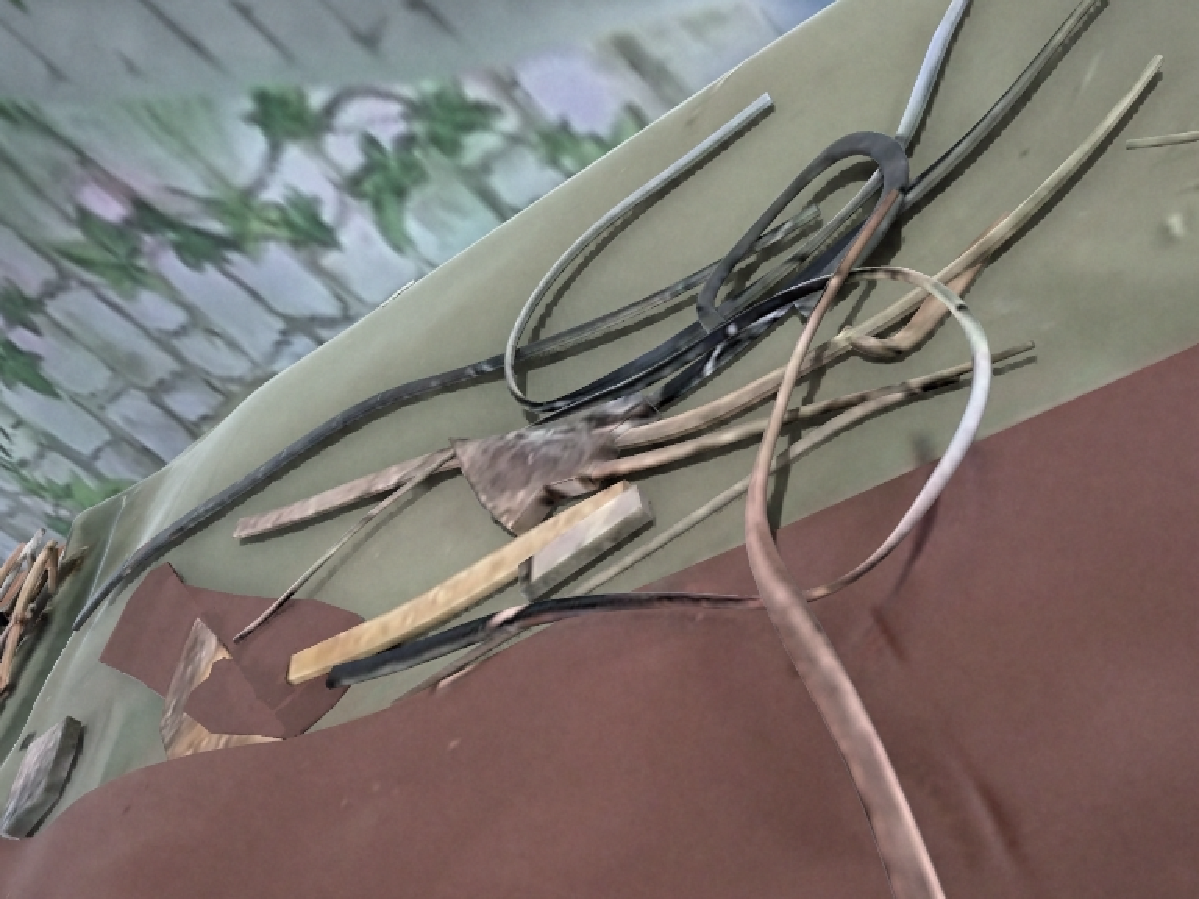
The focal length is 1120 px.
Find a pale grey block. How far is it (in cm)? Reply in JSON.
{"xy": [601, 526], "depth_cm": 21.5}
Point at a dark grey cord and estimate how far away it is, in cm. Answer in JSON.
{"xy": [327, 431], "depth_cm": 33.4}
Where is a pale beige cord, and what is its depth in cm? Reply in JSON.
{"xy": [989, 241], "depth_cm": 18.9}
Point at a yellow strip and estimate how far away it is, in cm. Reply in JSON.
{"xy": [469, 579], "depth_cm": 24.2}
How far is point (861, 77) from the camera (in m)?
0.261
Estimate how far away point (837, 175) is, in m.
0.246
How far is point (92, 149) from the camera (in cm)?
44.7
